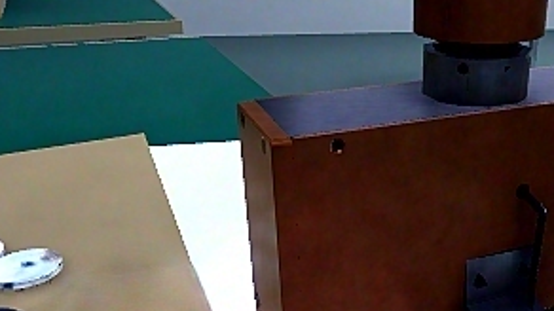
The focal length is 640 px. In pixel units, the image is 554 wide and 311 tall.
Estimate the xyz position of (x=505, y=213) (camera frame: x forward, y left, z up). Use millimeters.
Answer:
(208, -78, -19)

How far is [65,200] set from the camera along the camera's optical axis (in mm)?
640

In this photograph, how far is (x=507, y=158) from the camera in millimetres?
201

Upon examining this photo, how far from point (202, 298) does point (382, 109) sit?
302mm

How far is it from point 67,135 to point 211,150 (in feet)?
0.613

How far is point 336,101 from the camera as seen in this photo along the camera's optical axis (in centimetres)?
21.1

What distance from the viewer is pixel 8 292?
0.491m

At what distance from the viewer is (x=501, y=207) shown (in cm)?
20.7

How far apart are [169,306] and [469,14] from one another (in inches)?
13.26

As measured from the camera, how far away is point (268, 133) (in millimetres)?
184

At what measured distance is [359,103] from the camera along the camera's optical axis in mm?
208

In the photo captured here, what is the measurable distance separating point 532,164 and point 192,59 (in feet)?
3.399

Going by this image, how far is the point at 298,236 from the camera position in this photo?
190 mm

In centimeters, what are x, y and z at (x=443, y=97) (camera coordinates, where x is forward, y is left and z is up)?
(20.4, -5.4, 1.9)

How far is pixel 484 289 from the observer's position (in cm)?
21.4

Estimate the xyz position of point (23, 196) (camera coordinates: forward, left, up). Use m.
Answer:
(0.653, 0.232, -0.039)

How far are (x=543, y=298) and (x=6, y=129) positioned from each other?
0.755m
